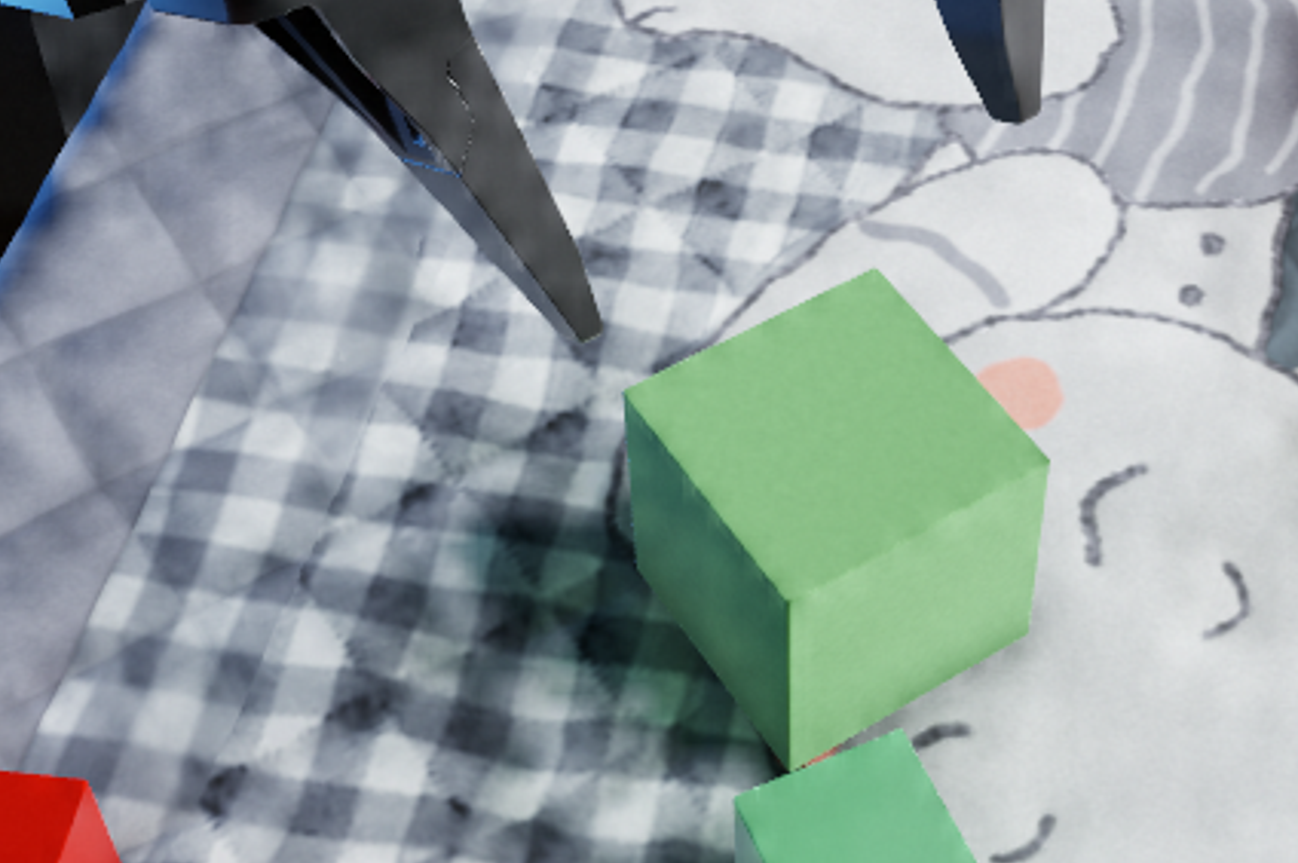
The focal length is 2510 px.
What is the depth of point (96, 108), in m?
0.512
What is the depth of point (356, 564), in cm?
43.9
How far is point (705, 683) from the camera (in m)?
0.426
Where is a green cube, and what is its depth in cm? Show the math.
Location: (874, 491)
Opposite edges: (739, 334), (942, 684)
Size in the image = √((942 - 739)² + (684 - 334)²) = 405 px
Real size ≈ 6.9 cm
Depth = focal length · real size / size in the image = 2510 · 6.9 / 405 = 42.8 cm
